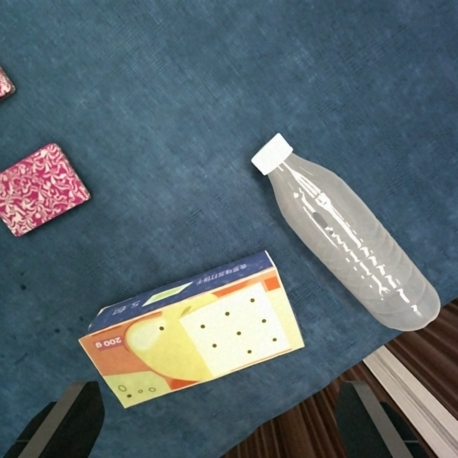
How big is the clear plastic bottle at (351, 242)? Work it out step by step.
True size ≈ 20.2 cm
Opposite edges: (280, 163), (426, 325)
Apparent size = √((426 − 280)² + (325 − 163)²) = 218 px
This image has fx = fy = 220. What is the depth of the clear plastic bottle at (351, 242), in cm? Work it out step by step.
Distance from the camera = focal length × true size ÷ apparent size = 220 × 20.2 ÷ 218 = 20.4 cm
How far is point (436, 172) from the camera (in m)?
0.238
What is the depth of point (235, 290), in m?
0.203
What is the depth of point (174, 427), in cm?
30.5
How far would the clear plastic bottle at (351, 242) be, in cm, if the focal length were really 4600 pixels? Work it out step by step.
Distance from the camera = focal length × true size ÷ apparent size = 4600 × 20.2 ÷ 218 = 426.2 cm
